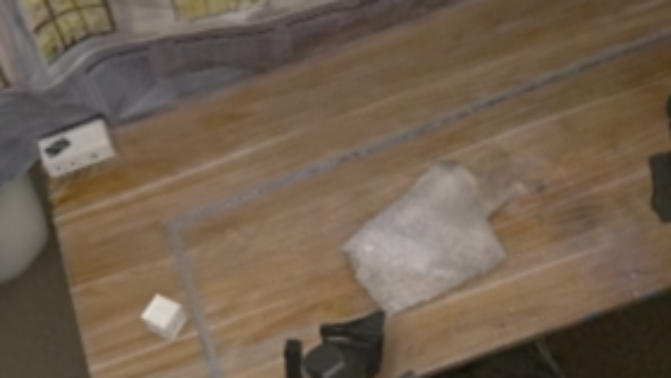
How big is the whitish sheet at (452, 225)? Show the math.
Physical size ≈ 32.3 cm
Edge pixels: (371, 296), (501, 184)
Size in the image = √((501 − 371)² + (296 − 184)²) = 172 px
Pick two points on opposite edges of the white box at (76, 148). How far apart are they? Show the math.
Physical size ≈ 14.0 cm
Edge pixels: (43, 160), (109, 138)
Size in the image = √((109 − 43)² + (160 − 138)²) = 70 px
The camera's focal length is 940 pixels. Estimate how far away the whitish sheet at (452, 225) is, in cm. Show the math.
Depth = focal length × physical size ÷ size in the image = 940 × 32.3 ÷ 172 = 176.5 cm
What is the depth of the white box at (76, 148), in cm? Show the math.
Depth = focal length × physical size ÷ size in the image = 940 × 14.0 ÷ 70 = 188.0 cm
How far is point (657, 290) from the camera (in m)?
1.57
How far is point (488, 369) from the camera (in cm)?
247.7
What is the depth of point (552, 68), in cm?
180.6
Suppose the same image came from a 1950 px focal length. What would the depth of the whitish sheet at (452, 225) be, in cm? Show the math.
Depth = focal length × physical size ÷ size in the image = 1950 × 32.3 ÷ 172 = 366.2 cm
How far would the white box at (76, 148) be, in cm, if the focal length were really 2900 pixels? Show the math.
Depth = focal length × physical size ÷ size in the image = 2900 × 14.0 ÷ 70 = 580.0 cm
